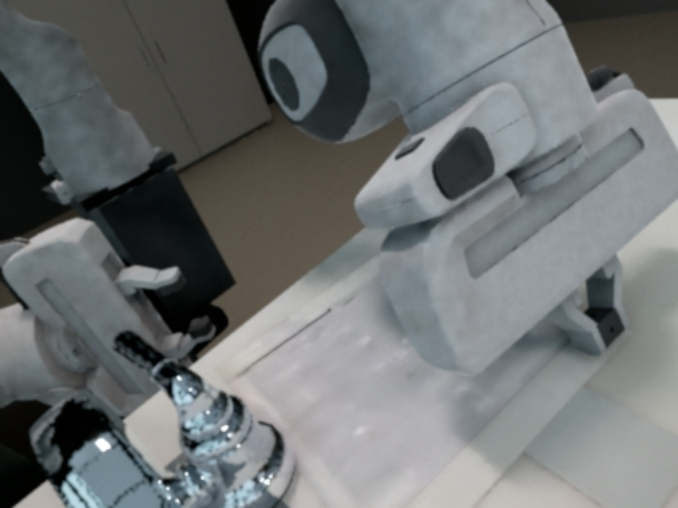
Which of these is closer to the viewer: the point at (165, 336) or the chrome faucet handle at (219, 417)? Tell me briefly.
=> Pretty sure it's the chrome faucet handle at (219, 417).
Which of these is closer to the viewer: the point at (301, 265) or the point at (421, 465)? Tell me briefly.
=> Pretty sure it's the point at (421, 465).
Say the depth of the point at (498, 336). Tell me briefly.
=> It's about 22.5 cm away.
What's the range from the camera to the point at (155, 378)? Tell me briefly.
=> 24.8 cm, roughly.
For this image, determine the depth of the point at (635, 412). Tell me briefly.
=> It's roughly 23.6 cm from the lens.
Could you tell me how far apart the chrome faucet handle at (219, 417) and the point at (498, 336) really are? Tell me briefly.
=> About 13.9 cm, straight-line.
